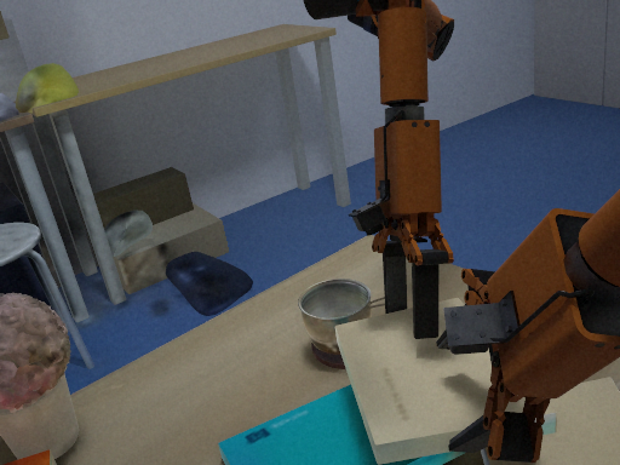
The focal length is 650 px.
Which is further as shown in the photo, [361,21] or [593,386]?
[361,21]

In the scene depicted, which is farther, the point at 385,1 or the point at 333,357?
the point at 333,357

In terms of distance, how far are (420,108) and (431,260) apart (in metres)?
0.144

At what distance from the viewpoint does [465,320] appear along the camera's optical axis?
41.5 cm

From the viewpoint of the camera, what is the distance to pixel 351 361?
584 mm

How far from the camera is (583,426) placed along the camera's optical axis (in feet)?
1.860

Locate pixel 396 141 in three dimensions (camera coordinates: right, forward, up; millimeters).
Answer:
(75, 566, 79)

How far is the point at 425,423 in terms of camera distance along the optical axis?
1.637 ft

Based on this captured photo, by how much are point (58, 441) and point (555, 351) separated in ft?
1.668

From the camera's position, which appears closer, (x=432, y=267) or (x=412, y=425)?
(x=412, y=425)

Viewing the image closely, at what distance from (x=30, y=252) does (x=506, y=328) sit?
173.2cm

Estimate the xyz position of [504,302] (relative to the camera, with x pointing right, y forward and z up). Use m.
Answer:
(0.120, 0.405, -0.043)

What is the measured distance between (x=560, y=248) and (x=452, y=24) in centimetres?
58.9

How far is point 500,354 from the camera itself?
409 mm

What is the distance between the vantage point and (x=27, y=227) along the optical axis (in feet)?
6.480

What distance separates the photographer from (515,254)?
40.8cm

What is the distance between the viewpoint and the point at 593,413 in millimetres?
579
